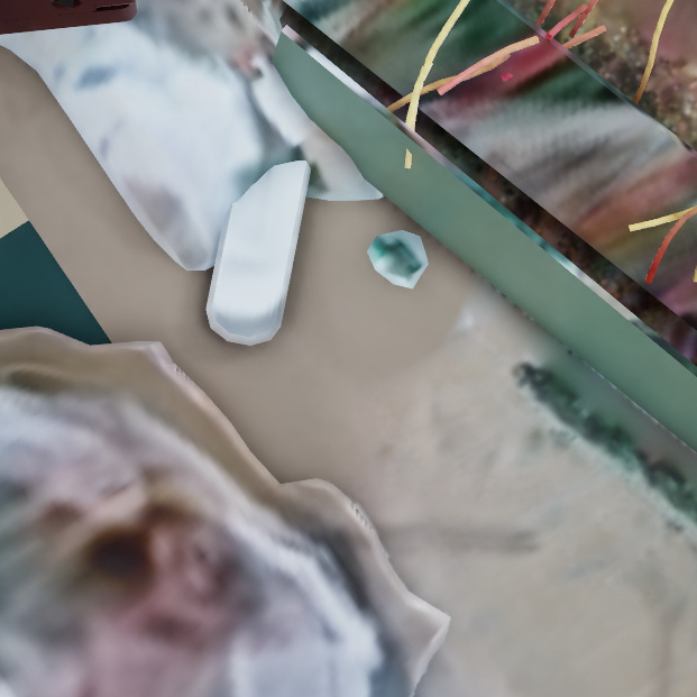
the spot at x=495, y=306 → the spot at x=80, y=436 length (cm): 11.7
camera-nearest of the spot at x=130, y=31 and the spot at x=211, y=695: spot at x=211, y=695
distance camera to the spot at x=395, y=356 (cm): 27.9
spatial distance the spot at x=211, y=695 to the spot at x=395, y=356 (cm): 10.4
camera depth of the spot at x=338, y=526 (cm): 26.3
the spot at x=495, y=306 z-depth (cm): 28.2
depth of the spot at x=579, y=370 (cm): 28.3
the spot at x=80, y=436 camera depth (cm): 21.5
